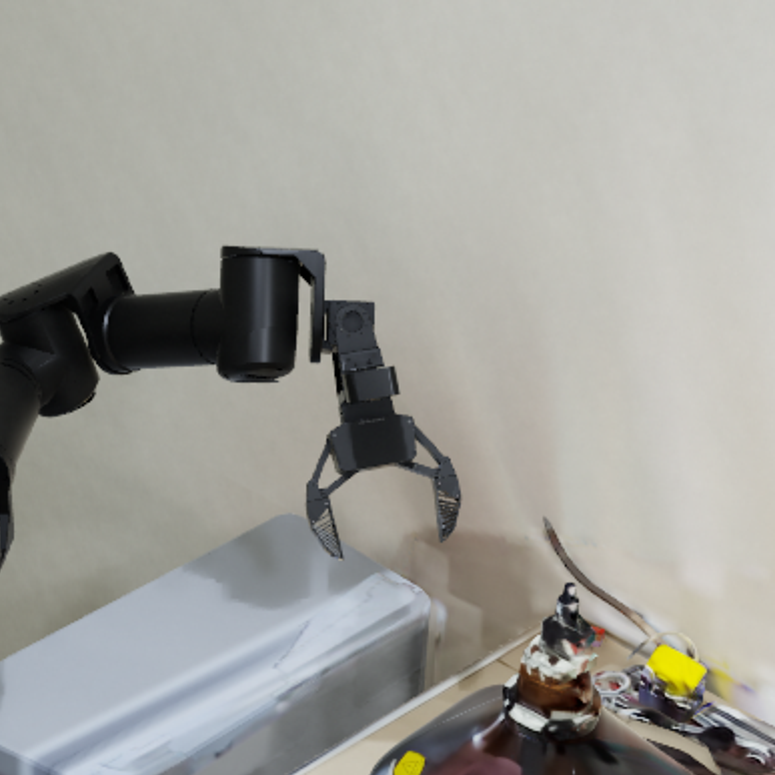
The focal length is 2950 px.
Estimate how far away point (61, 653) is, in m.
3.144
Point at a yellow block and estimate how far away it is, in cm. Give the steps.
Position in the image: (681, 679)
Edges: (643, 669), (702, 698)
Apparent size = sqrt((702 - 643)^2 + (698 - 669)^2) = 66 px
Actual size: about 6.7 cm
Distance = focal length * actual size / apparent size = 2950 * 6.7 / 66 = 299.5 cm
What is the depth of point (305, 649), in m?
3.158
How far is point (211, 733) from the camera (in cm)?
301.9
